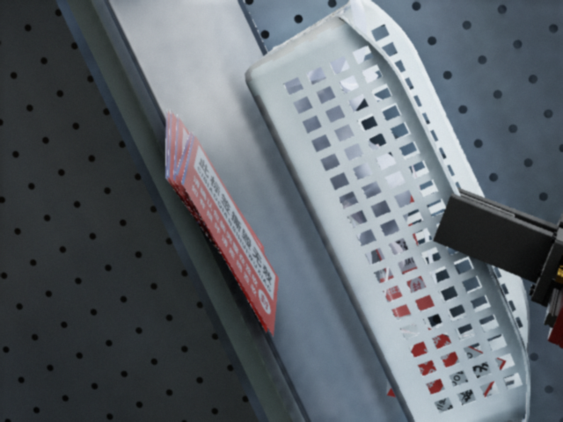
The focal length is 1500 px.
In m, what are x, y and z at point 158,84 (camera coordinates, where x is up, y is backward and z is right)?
(0.062, -0.738, -0.061)

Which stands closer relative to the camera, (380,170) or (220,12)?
(380,170)

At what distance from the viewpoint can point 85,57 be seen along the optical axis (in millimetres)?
719

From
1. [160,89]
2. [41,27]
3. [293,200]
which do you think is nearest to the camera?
[160,89]

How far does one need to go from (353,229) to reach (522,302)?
16.0cm

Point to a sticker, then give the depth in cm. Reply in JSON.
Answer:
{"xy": [218, 220], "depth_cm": 71.0}

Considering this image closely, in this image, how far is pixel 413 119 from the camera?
83.7cm

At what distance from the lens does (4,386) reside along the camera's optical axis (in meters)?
1.089

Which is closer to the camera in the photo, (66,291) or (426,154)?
(426,154)

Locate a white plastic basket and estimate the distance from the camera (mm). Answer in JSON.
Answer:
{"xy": [326, 207], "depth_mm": 861}

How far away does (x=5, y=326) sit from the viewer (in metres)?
1.079

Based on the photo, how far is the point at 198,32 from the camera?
0.852 metres

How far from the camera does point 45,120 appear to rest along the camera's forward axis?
1.038m

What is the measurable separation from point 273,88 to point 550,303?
7.82 inches

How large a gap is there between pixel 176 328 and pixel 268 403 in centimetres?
32.3

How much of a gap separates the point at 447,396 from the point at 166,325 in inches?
10.05

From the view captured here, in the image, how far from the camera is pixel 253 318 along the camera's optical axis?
729 millimetres

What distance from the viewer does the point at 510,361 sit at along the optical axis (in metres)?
0.967

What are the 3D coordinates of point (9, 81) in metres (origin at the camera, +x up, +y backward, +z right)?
(0.090, -1.037, -0.189)
